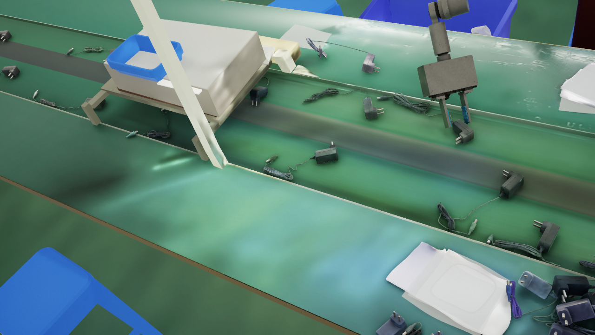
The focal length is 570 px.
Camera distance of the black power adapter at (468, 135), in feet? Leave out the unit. 4.9
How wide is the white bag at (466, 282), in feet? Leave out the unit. 0.5
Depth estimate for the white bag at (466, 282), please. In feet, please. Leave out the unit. 4.0
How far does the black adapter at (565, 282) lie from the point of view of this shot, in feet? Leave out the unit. 3.7
